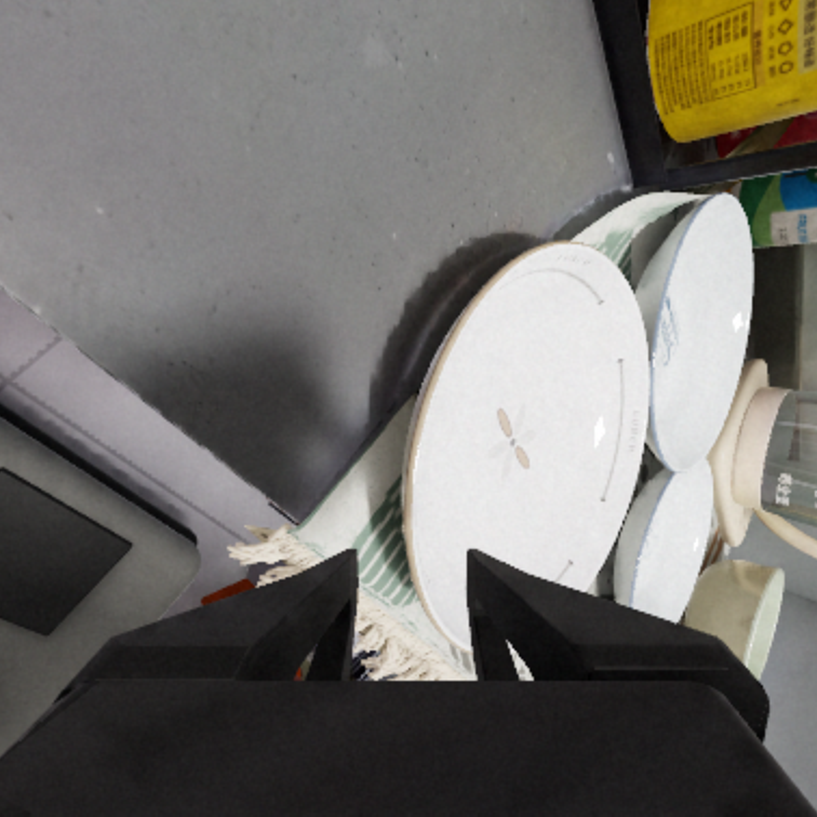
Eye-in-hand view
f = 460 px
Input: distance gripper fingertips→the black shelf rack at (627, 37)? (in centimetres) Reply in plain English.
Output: Approximately 28.5cm.
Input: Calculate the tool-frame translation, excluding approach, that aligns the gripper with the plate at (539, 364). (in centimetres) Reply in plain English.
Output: Go 6.8cm to the right and 4.0cm up.
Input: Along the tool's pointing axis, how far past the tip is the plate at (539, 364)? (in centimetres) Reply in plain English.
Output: Roughly 12.8cm ahead of the tips.
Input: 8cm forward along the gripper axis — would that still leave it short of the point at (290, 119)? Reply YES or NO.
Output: NO
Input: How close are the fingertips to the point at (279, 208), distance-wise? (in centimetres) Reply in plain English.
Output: Approximately 11.8cm.
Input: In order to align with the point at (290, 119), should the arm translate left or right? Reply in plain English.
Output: Left for the point at (290, 119).
